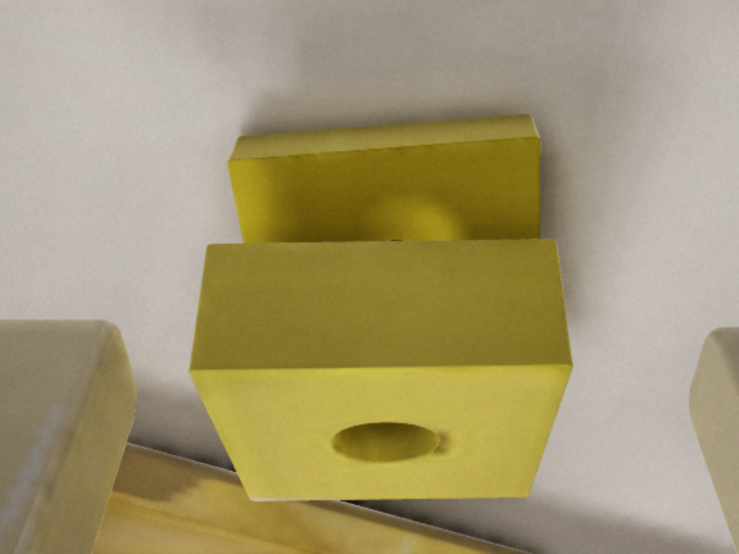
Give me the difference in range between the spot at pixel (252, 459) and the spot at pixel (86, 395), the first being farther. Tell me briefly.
Roughly 1.3 inches farther from the camera.
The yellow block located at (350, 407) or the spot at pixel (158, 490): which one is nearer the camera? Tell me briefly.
Should be the yellow block located at (350, 407).
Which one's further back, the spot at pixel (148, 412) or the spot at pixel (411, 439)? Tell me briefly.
The spot at pixel (148, 412) is the more distant one.
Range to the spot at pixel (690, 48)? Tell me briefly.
Looks like 5.4 inches.
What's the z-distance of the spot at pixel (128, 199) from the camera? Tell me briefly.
About 6.0 inches from the camera.
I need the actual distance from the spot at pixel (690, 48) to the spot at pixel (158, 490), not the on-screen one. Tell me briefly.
It's about 5.0 inches.
